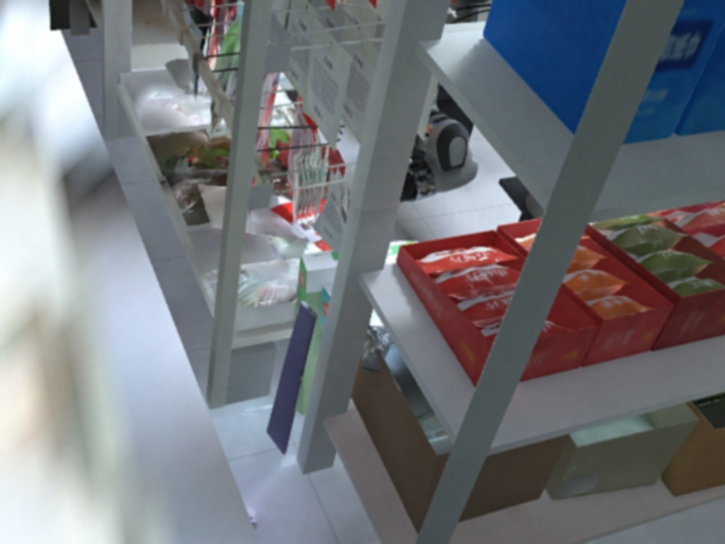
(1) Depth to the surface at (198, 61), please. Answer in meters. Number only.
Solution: 1.90
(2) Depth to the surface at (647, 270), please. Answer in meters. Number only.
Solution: 1.53
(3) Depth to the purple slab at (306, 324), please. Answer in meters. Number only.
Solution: 1.62
